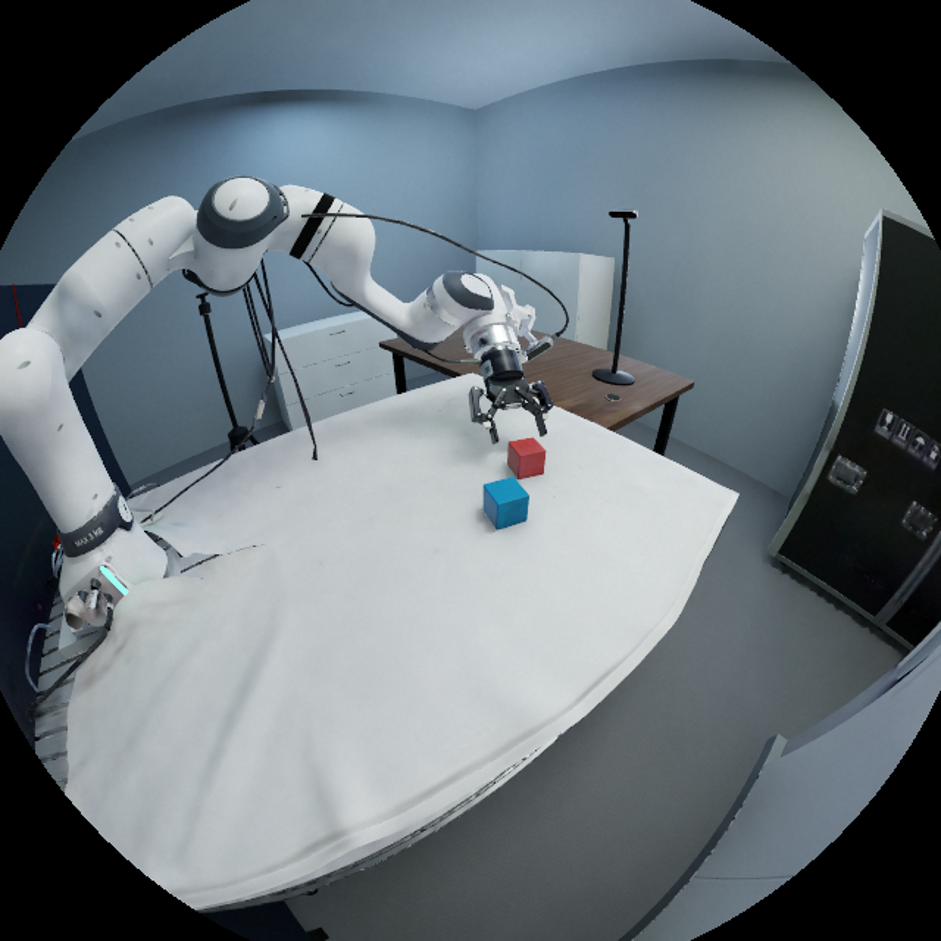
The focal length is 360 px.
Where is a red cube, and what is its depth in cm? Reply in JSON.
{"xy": [524, 466], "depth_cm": 58.8}
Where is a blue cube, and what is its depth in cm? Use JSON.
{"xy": [506, 512], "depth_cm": 48.7}
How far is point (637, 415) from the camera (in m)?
0.903
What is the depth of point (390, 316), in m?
0.593
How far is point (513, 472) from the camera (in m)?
0.612
